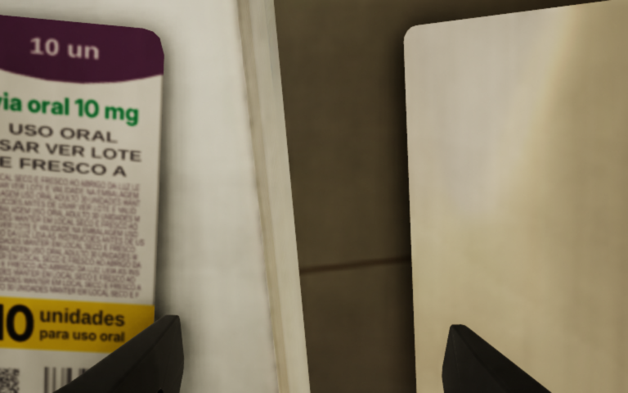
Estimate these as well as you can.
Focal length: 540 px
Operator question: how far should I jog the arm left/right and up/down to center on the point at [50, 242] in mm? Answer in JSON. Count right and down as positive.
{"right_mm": -59, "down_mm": -15}

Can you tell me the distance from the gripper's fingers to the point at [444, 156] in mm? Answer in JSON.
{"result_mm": 132}

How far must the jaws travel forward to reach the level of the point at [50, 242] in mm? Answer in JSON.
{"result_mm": 14}

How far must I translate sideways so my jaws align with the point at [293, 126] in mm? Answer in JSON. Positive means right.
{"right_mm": -12}

